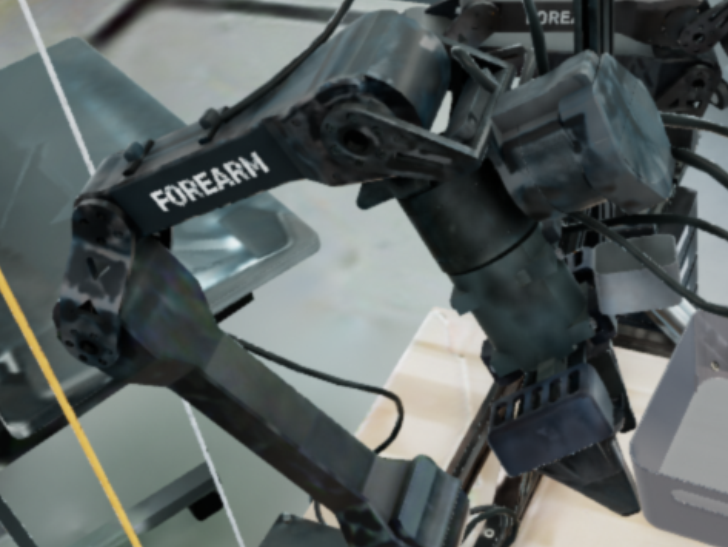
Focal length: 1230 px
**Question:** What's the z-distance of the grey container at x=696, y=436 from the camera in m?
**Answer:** 1.045

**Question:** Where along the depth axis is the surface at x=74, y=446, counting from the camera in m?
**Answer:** 2.303

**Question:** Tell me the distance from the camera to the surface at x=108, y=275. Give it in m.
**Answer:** 0.701

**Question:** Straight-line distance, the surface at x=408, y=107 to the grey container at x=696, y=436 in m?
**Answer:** 0.592

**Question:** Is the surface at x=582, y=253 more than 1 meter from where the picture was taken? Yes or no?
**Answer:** no

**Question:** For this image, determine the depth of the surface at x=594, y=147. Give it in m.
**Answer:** 0.545

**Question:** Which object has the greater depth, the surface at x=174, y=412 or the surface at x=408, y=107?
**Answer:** surface at x=174, y=412

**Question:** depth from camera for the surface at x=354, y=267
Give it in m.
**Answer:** 2.549

